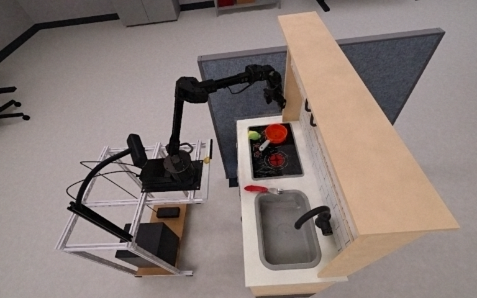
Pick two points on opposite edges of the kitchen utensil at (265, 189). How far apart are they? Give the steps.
True span: about 13.6 cm
Opposite edges: (244, 187), (282, 192)
Apparent span = sqrt((282 - 244)^2 + (192 - 187)^2) = 38 px
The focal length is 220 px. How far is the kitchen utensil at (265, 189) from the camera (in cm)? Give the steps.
Distance = focal length * true span / apparent span = 220 * 13.6 / 38 = 78.7 cm
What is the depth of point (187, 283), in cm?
122.0
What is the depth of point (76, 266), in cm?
133.8
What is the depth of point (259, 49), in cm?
95.3
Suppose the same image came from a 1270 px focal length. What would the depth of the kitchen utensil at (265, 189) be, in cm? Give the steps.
Distance = focal length * true span / apparent span = 1270 * 13.6 / 38 = 454.5 cm
